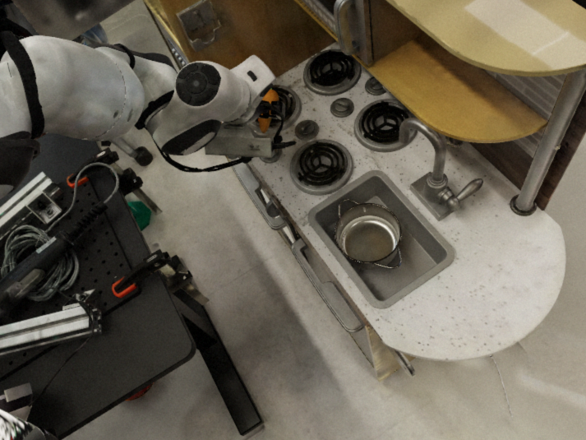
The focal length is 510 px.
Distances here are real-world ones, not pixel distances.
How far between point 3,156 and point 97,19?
75.9 centimetres

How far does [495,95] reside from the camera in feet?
2.57

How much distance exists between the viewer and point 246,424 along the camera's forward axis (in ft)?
4.52

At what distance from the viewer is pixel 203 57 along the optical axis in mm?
1053

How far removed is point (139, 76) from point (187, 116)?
0.11 m

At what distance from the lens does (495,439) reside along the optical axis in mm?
1289

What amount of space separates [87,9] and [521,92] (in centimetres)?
89.8

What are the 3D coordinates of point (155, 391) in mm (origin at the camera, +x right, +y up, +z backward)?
(-405, -507, -1501)

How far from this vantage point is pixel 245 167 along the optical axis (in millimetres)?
1271

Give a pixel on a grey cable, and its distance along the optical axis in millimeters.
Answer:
(10,248), 908 millimeters

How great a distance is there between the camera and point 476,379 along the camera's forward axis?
53.54 inches

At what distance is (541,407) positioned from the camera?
1.30 meters

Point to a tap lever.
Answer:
(452, 202)

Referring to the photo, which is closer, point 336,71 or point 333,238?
point 333,238

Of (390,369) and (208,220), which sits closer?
(390,369)

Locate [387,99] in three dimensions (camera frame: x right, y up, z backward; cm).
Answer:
(20.7, 26.5, -111.2)

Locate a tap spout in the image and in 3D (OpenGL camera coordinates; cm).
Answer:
(406, 127), at (19.6, 15.9, -87.7)

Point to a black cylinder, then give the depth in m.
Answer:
(17,280), 0.839 m

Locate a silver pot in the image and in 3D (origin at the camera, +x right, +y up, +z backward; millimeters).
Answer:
(366, 229), at (153, -19, -1062)

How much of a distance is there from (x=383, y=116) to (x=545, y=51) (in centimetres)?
51.3

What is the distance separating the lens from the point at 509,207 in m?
0.96
